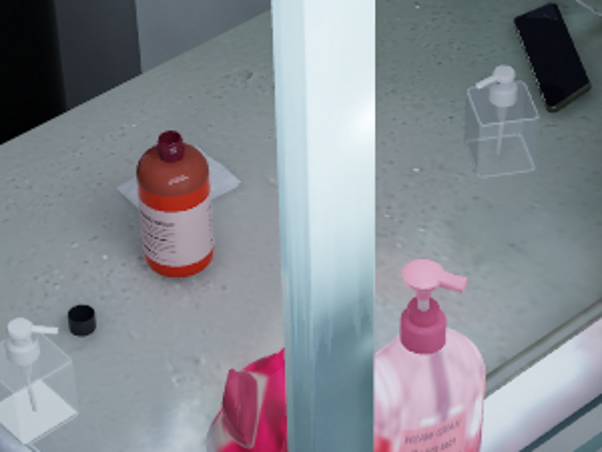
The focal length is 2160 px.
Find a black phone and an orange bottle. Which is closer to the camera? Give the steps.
Black phone: at (554, 61), depth ≈ 237.4 cm
Orange bottle: at (167, 177), depth ≈ 203.5 cm
Compare the depths: 203.5 < 237.4
Answer: orange bottle
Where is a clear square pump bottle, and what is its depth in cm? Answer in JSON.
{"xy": [9, 388], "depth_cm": 190.0}
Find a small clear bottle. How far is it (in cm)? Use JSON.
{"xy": [486, 123], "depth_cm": 219.5}
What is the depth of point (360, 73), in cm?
128.1
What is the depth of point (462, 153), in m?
2.272
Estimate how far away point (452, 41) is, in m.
2.419
